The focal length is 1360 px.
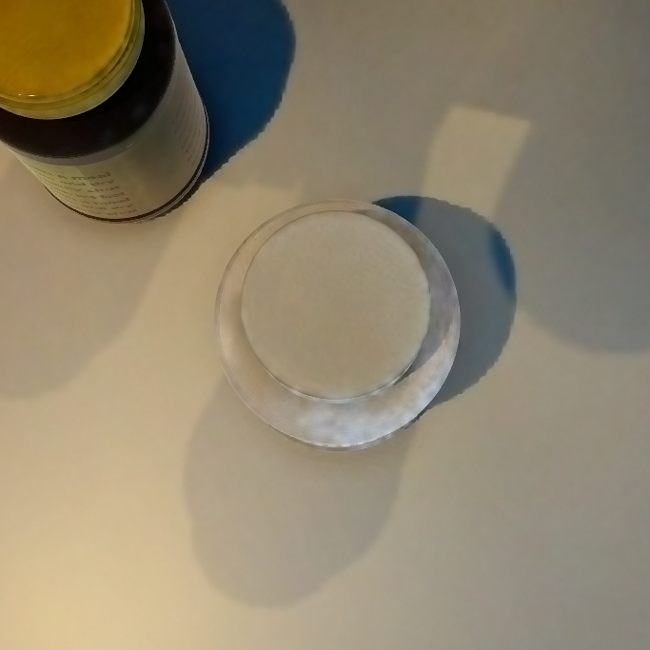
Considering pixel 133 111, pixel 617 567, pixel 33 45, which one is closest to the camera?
pixel 33 45

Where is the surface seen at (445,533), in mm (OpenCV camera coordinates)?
(33, 56, 367)

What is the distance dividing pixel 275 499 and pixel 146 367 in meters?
0.051

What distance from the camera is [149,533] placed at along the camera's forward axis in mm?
368

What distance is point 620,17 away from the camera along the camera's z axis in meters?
0.384

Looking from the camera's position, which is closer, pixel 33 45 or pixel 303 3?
pixel 33 45

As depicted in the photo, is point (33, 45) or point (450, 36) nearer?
point (33, 45)

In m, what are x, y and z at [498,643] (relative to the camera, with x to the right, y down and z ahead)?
(0.046, 0.085, 0.363)

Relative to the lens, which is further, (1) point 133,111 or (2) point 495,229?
(2) point 495,229

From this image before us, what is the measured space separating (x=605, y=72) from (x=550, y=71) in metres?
0.015

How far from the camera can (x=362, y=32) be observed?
384mm

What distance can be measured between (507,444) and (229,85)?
0.127 m

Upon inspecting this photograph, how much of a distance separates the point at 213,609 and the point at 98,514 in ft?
0.133

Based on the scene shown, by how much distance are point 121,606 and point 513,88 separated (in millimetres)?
179

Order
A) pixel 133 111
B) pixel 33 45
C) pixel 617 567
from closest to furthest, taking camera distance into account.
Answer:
pixel 33 45 < pixel 133 111 < pixel 617 567

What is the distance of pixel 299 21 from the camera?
0.385 meters

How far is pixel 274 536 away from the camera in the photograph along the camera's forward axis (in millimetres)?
368

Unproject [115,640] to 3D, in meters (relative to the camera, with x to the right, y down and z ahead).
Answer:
(-0.056, 0.085, 0.365)

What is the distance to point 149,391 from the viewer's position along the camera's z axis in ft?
1.224

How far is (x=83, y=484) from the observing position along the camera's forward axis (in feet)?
1.215

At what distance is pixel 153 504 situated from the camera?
369mm

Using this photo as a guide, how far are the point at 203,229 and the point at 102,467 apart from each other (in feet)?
0.233

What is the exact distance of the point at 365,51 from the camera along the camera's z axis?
384 millimetres
